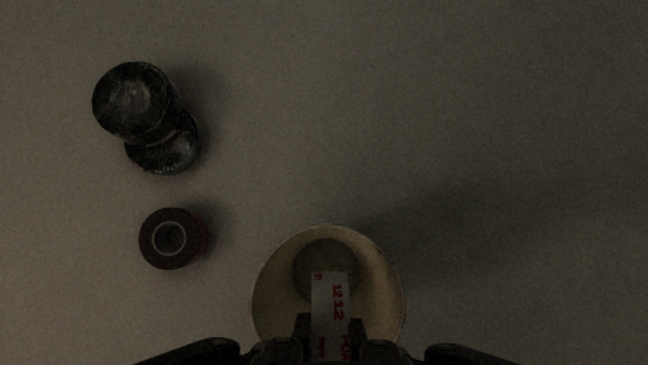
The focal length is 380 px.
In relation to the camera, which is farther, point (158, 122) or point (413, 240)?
point (413, 240)

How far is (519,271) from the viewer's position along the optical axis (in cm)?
35.0

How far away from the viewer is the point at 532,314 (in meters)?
0.35

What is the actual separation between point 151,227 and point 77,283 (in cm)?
9.6

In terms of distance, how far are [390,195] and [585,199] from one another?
18.1 centimetres

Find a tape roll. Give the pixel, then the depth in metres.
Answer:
(153,242), 0.324 metres

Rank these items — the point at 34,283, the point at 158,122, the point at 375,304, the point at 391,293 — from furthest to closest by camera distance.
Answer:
the point at 34,283, the point at 158,122, the point at 375,304, the point at 391,293

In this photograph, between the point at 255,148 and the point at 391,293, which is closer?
the point at 391,293

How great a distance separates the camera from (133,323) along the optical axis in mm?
345

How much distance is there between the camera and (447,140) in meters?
0.36

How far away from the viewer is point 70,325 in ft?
1.13

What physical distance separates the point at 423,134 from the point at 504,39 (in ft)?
0.41

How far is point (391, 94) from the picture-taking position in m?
0.37

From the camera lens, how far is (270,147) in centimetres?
36.1

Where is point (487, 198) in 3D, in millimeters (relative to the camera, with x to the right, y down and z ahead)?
(152, 15, 356)

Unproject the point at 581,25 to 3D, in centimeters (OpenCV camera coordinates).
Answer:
(25.1, -15.2, 37.3)

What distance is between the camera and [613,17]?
0.37 m

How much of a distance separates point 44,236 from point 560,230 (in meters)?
0.47
